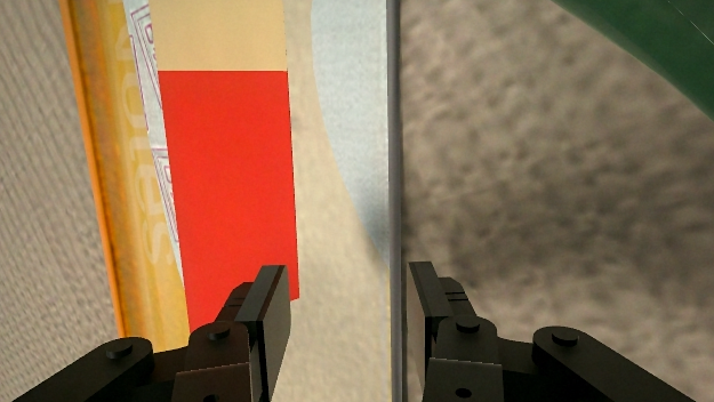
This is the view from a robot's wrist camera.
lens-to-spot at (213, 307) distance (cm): 22.9
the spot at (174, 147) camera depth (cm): 21.7
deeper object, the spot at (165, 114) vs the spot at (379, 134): spot at (165, 114)
